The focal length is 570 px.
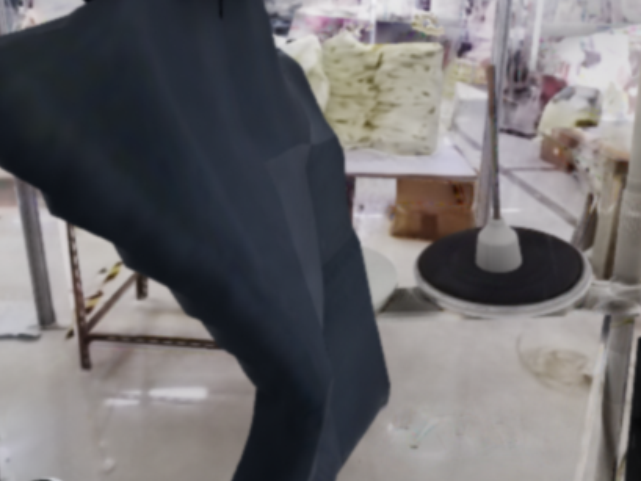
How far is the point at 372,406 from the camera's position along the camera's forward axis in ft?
0.648

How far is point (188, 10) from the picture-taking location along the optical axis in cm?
8.6

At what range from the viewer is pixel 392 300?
1.389 feet

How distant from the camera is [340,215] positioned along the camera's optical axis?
0.187m

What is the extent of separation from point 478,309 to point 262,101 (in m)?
0.292

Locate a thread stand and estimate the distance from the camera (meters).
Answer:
(481, 267), 0.408 meters

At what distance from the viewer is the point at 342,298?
0.594ft

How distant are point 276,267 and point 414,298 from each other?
33.5cm

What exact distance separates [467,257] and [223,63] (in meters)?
0.354

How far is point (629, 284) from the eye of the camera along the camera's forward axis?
41.2cm

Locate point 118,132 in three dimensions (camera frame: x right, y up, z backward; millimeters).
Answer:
(-25, 14, -70)

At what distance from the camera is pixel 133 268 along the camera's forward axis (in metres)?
0.082

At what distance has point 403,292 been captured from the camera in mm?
434

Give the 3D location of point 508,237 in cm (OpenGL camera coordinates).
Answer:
(13.3, 0.6, -39.4)
